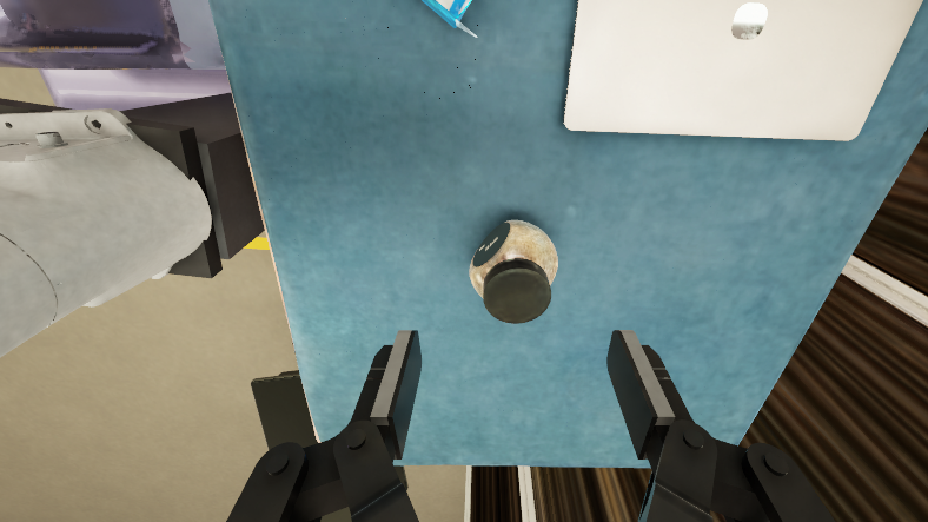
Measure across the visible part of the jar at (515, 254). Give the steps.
Physical size ≈ 9.3 cm
Edges: (470, 263), (554, 247)
Size in pixels = sqrt((554 - 470)^2 + (263 - 247)^2) = 86 px
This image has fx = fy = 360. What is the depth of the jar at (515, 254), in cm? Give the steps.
Depth = focal length * physical size / size in pixels = 360 * 9.3 / 86 = 38.9 cm
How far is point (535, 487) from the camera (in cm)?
112.2
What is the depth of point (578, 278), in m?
0.448
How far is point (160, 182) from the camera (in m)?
0.338
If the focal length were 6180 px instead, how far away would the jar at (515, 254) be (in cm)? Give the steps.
Depth = focal length * physical size / size in pixels = 6180 * 9.3 / 86 = 668.3 cm
